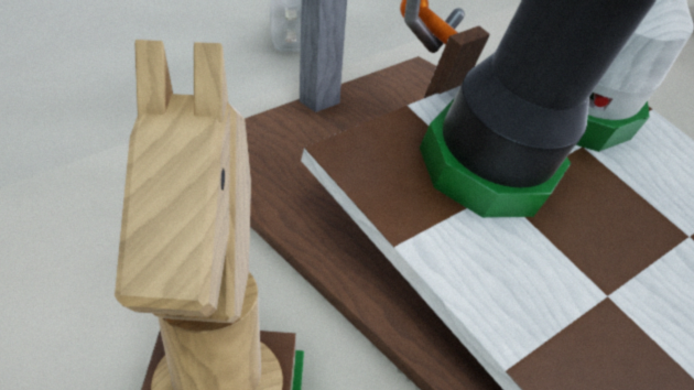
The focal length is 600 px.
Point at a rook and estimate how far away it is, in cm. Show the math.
Location: (562, 51)
Opposite edges: (496, 49), (589, 100)
Size in the image = sqrt((589 - 496)**2 + (100 - 49)**2) = 106 px
Actual size ~ 3.0 cm
Depth = focal length * actual size / size in the image = 600 * 3.0 / 106 = 17.0 cm
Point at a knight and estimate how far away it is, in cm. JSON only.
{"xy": [213, 302], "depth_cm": 10.4}
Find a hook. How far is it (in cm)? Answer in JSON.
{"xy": [434, 44], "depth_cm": 23.1}
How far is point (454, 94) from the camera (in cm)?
23.3
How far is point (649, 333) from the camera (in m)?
0.181
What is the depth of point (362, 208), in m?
0.192
